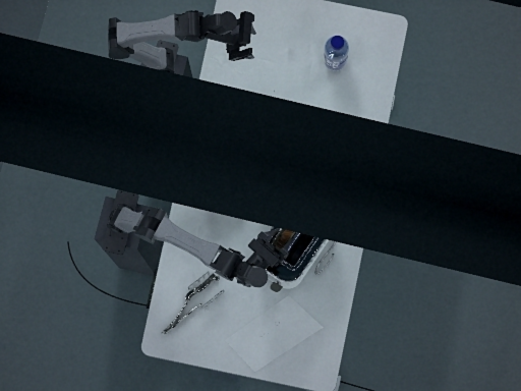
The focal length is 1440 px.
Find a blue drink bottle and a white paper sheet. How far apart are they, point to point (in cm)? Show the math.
Blue drink bottle: at (331, 58), depth: about 433.3 cm
White paper sheet: at (281, 319), depth: about 433.0 cm
Offset across the image: about 80.0 cm
Depth offset = 433.3 - 433.0 = 0.3 cm
Straight-line distance = sqrt(offset across the image^2 + depth offset^2) = sqrt(80.0^2 + 0.3^2) = 80.0 cm
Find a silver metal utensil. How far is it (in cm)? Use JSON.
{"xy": [191, 294], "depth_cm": 433.1}
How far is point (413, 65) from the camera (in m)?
5.290
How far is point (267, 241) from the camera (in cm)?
406.2
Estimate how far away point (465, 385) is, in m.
5.074
